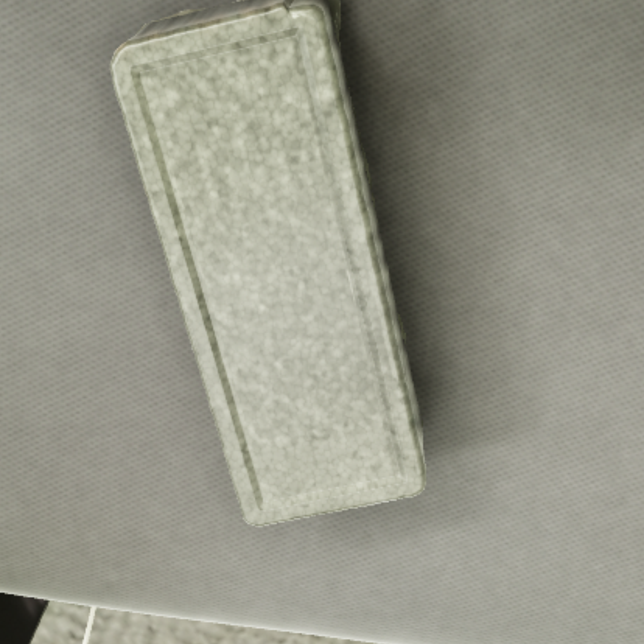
Checking: how far is the eraser at (x=209, y=147) from my camera right now, in mm? Leave out the unit.
233
Checking: how far is pixel (x=484, y=332) from my camera right now, in mm? Leave out the unit.
279
Checking: how far is pixel (x=271, y=31) from my camera right now, in mm? Leave out the unit.
222
Checking: how far is pixel (x=137, y=557) from my camera right now, in mm? Leave out the unit.
316
Checking: how far is pixel (x=28, y=461) from my camera right now, in mm? Leave out the unit.
300
Checking: how far is pixel (x=392, y=638) from my camera right now, in mm? Leave out the unit.
335
Distance to pixel (x=458, y=540) exceeds distance to pixel (x=405, y=80) by how much, in mm? Leave out the unit.
51
The eraser at (x=209, y=147) from pixel (x=484, y=332), distance, in mm? Leave out the unit.
94
